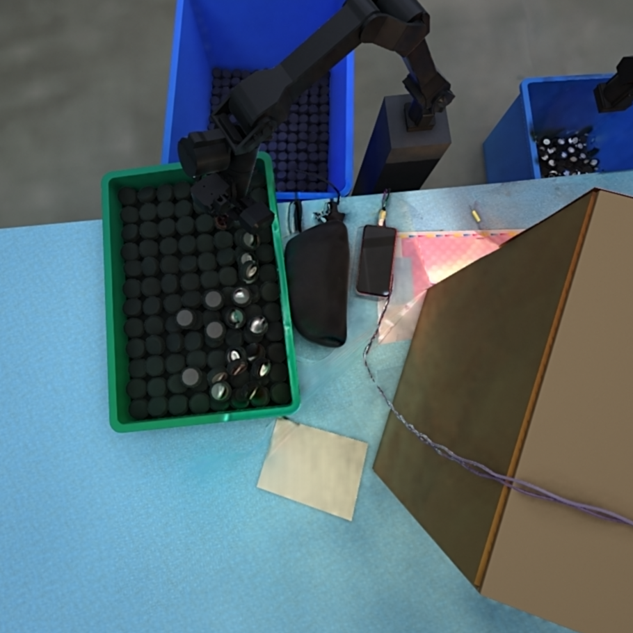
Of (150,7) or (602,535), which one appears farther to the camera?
(150,7)

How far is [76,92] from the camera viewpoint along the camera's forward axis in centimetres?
157.2

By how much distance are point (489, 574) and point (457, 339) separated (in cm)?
33.0

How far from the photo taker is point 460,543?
1.308 ft

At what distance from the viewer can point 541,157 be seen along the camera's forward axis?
1622 millimetres

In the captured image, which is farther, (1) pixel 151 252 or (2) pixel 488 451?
(1) pixel 151 252

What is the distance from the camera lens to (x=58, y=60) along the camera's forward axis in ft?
5.224

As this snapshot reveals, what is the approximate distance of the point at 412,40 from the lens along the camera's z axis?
55.5cm

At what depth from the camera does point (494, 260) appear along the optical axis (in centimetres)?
59.7

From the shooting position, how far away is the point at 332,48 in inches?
19.64

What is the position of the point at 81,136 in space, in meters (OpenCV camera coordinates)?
(-1.079, -0.819, 1.538)

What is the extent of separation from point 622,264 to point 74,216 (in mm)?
1778

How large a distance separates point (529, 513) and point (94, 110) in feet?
6.724

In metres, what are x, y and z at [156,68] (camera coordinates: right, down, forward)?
(-0.755, -1.154, 1.619)

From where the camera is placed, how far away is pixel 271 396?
0.743 m

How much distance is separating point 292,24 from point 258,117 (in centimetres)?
83.8

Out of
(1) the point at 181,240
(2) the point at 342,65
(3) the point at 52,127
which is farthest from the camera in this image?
(3) the point at 52,127
